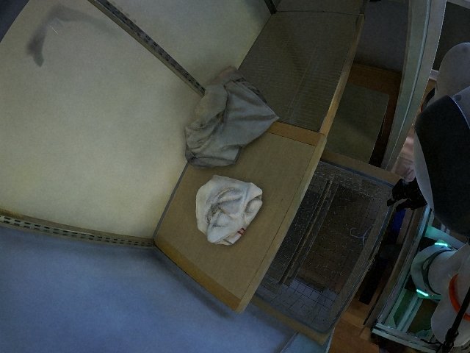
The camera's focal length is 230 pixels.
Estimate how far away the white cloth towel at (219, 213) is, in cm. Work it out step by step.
Actual size: about 19.4 cm
Edges: (205, 235), (242, 180)
Size in pixels = sqrt((242 - 205)^2 + (235 - 180)^2) = 66 px
Depth = focal length * actual size / size in pixels = 230 * 19.4 / 66 = 67.6 cm
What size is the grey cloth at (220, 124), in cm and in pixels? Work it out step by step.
Actual size: about 36.5 cm
Edges: (186, 159), (256, 89)
Size in pixels = sqrt((256 - 186)^2 + (159 - 89)^2) = 99 px
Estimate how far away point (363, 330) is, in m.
0.564
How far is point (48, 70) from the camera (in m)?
0.392
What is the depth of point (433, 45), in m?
0.336
